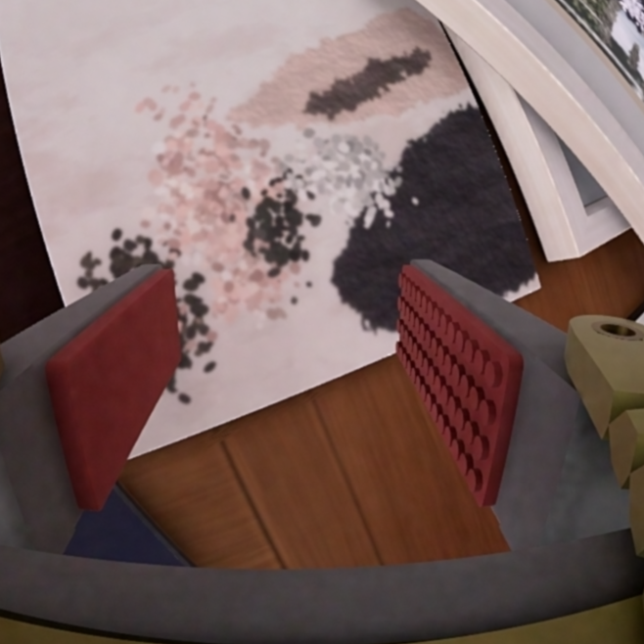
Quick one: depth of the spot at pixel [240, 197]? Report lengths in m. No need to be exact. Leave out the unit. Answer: 0.18
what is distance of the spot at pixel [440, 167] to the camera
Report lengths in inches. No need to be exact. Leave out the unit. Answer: 8
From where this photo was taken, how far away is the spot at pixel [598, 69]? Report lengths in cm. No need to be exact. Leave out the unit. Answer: 20
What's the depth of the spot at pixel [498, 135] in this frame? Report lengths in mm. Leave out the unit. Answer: 229
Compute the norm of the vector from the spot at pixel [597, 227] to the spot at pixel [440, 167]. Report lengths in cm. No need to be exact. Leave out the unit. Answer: 9
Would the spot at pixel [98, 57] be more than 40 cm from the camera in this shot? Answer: no
